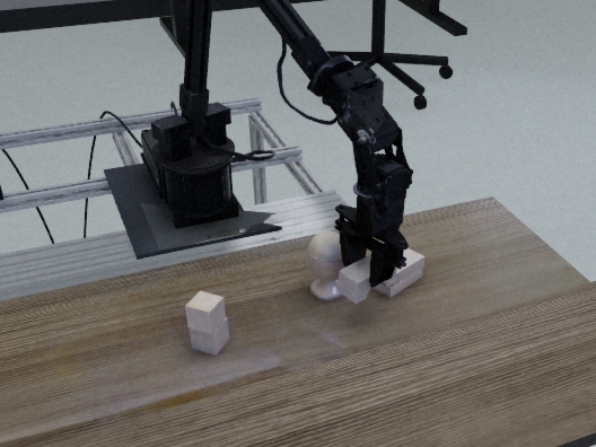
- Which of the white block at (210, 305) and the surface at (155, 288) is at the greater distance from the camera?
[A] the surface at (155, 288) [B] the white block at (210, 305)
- [A] the surface at (155, 288)
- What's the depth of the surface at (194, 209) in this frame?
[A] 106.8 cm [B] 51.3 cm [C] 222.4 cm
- [A] 106.8 cm
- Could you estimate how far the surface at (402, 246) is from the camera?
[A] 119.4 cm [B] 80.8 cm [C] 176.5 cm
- [B] 80.8 cm
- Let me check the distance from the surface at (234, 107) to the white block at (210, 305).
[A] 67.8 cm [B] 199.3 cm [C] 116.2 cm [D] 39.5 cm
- [A] 67.8 cm
